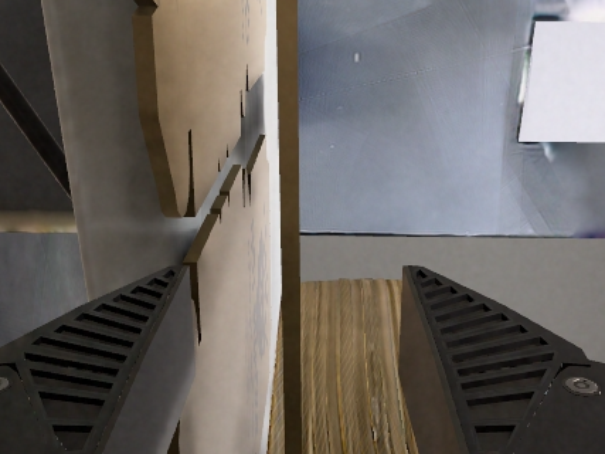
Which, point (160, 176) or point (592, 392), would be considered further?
point (160, 176)

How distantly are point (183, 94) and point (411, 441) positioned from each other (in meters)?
0.514

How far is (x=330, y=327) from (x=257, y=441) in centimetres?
36.1

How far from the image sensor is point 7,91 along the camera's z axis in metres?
0.527

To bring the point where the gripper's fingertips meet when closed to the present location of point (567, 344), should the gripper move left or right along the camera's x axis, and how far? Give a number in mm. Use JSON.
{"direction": "right", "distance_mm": 47}

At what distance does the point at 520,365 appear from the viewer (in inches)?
4.41

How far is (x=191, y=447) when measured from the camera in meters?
0.210

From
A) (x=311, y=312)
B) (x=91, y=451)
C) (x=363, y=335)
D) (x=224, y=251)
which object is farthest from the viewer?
(x=311, y=312)

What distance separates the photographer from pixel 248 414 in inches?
15.43

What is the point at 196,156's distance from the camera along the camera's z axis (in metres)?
0.214

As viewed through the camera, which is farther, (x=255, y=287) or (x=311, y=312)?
(x=311, y=312)

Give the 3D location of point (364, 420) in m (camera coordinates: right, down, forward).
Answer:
(0.060, 0.187, 0.657)

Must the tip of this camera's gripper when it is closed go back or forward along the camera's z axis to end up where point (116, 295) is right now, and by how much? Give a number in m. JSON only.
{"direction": "back", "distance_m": 0.020}

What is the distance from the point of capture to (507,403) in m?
0.102

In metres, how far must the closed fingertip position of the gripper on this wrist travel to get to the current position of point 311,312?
0.688

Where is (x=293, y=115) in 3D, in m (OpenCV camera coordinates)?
(-0.002, -0.025, 0.154)

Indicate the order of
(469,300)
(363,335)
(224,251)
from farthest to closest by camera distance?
(363,335) → (224,251) → (469,300)

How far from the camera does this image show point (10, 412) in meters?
0.100

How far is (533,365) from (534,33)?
77.7cm

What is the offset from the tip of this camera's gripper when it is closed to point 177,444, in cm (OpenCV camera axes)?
(-3.3, 4.0, 3.4)

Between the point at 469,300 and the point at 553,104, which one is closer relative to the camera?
the point at 469,300

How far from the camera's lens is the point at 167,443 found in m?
0.131

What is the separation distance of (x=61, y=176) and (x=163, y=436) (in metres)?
0.464

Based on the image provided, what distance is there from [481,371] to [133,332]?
61mm

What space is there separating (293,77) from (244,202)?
0.698 feet

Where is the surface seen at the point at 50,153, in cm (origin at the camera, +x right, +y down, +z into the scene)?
(-20.1, -5.8, 54.7)

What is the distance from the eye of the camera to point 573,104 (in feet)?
2.757
